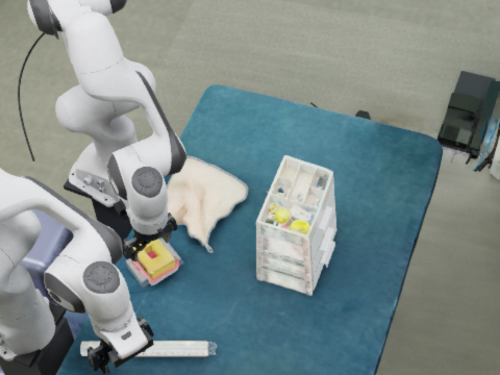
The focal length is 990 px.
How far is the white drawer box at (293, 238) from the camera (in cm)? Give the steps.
Real size ≈ 31.4 cm
Edge pixels: (279, 285), (317, 165)
Size in pixels = √((317 - 279)² + (285 - 165)²) = 126 px
Distance from the camera = focal length · real size / size in pixels = 990 · 31.4 / 126 = 246.7 cm
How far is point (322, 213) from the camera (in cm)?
231.0
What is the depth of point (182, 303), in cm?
244.5
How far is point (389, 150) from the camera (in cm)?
266.8
